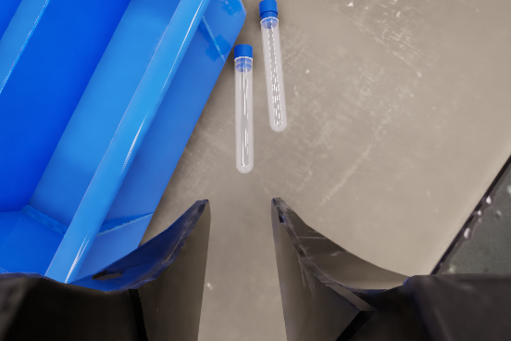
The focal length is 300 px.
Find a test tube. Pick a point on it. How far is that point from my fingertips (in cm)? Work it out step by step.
Where the fingertips would meet: at (239, 197), depth ~ 13.9 cm
Test tube: at (244, 70), depth ~ 19.9 cm
Forward = object depth - fingertip depth = 19.9 - 13.9 = 6.0 cm
Right of the fingertips ~ 0.2 cm
Down from the fingertips ~ -6.9 cm
Distance = sqrt(forward**2 + right**2 + down**2) = sqrt(6.0**2 + 0.2**2 + (-6.9)**2) = 9.1 cm
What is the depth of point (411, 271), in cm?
18.3
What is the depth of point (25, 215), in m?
0.202
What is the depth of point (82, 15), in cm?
18.6
